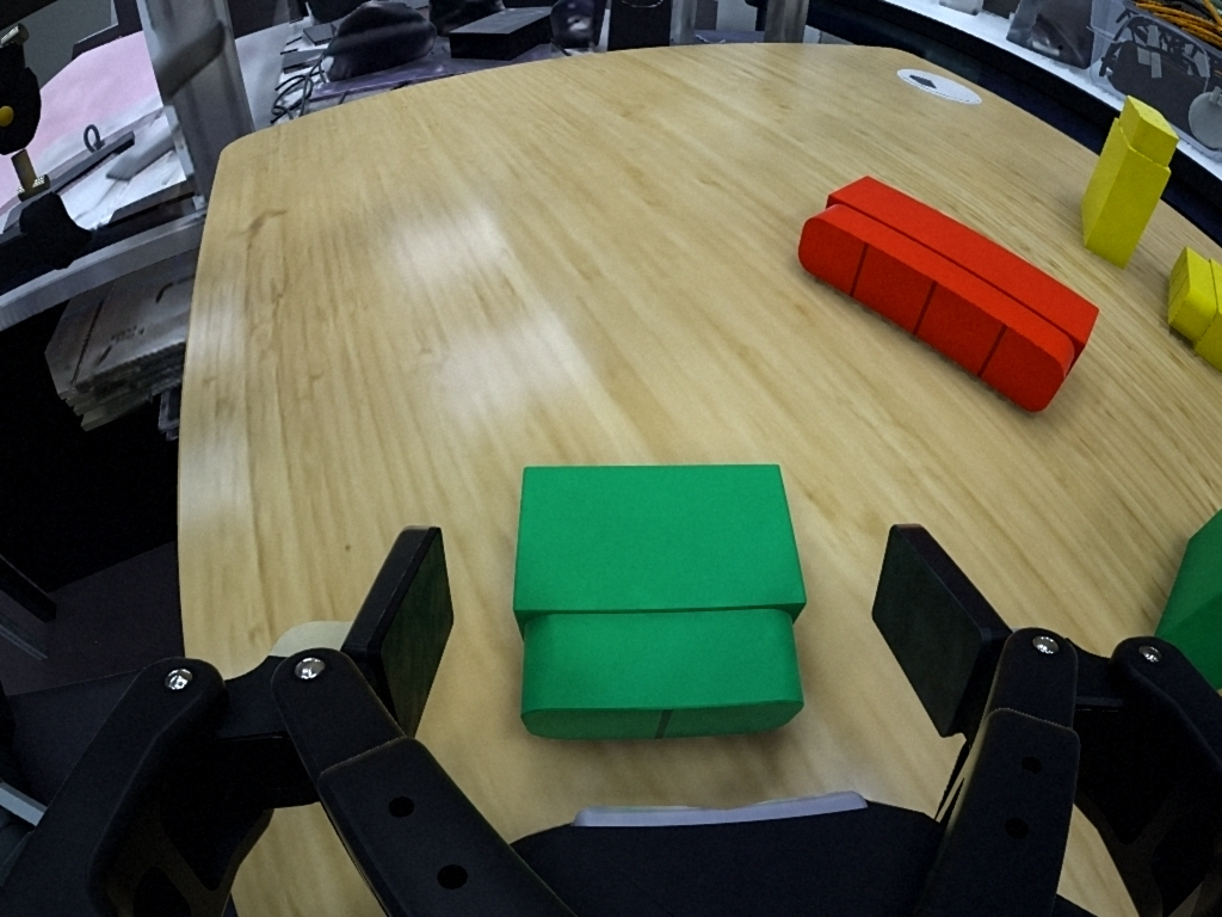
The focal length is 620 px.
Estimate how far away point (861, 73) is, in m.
0.49
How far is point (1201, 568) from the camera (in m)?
0.14
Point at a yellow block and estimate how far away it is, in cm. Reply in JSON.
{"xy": [1131, 145], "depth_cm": 23.9}
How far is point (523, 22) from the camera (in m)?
0.68
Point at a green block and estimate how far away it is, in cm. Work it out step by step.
Location: (664, 601)
Edge pixels: (513, 603), (806, 601)
Size in pixels = √((806 - 513)² + (603 - 601)²) = 293 px
Actual size ≈ 6.2 cm
Depth = focal length × actual size / size in pixels = 620 × 6.2 / 293 = 13.1 cm
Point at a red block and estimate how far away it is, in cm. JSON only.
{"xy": [1013, 305], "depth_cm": 19.9}
